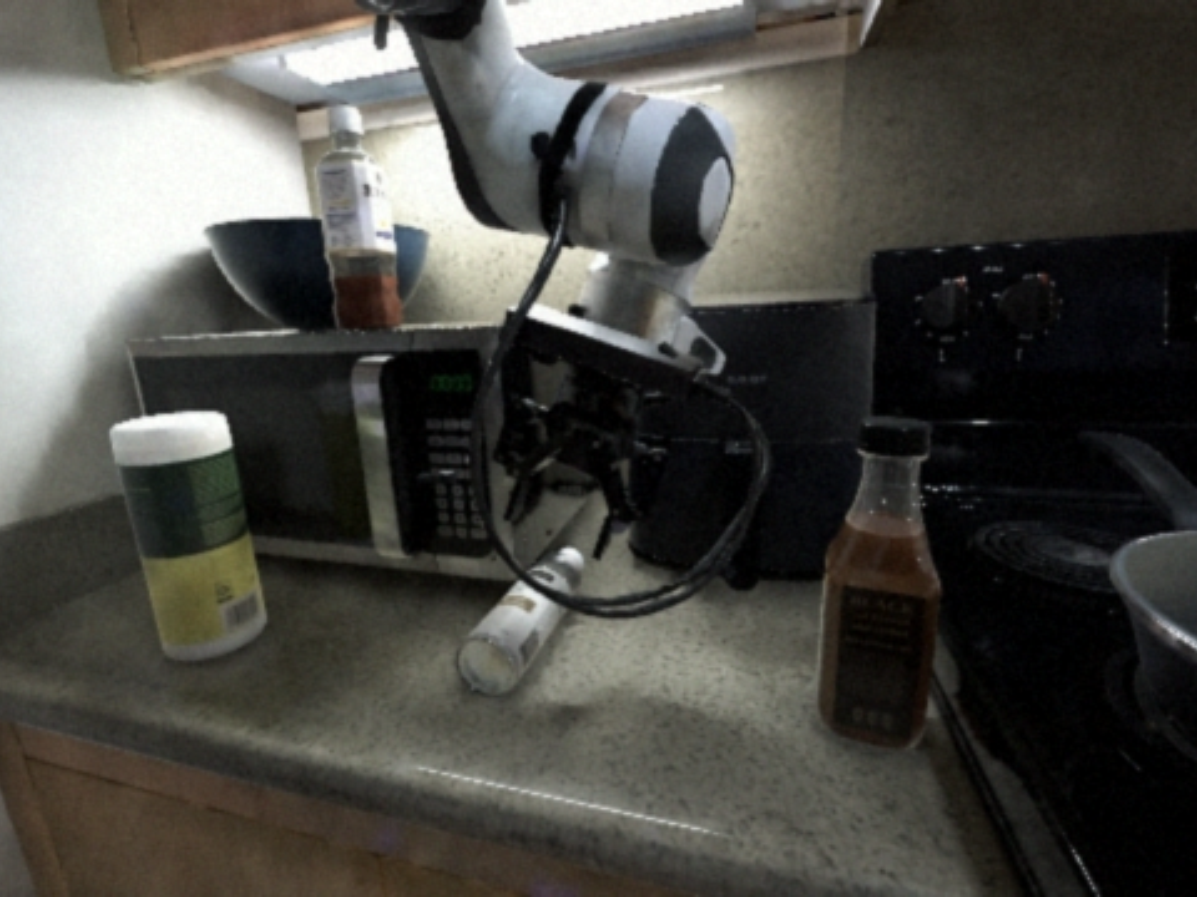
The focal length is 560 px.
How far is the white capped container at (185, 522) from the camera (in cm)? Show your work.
Actual size ≈ 17.9 cm
Edges: (176, 463), (215, 657)
Apparent size = √((215 - 176)² + (657 - 463)²) = 198 px
Distance from the camera = focal length · actual size / apparent size = 560 · 17.9 / 198 = 50.6 cm
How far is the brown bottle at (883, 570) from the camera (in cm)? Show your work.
Actual size ≈ 19.3 cm
Edges: (866, 744), (895, 458)
Apparent size = √((895 - 866)² + (744 - 458)²) = 287 px
Distance from the camera = focal length · actual size / apparent size = 560 · 19.3 / 287 = 37.7 cm
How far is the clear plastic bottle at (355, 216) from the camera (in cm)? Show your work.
Actual size ≈ 19.5 cm
Edges: (344, 129), (370, 328)
Apparent size = √((370 - 344)² + (328 - 129)²) = 201 px
Distance from the camera = focal length · actual size / apparent size = 560 · 19.5 / 201 = 54.3 cm
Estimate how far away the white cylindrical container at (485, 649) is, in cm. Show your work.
Actual size ≈ 5.2 cm
Edges: (481, 622), (533, 659)
Apparent size = √((533 - 481)² + (659 - 622)²) = 64 px
Distance from the camera = focal length · actual size / apparent size = 560 · 5.2 / 64 = 45.5 cm
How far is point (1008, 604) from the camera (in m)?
0.444
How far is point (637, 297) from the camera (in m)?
0.410
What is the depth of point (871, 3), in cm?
62.5
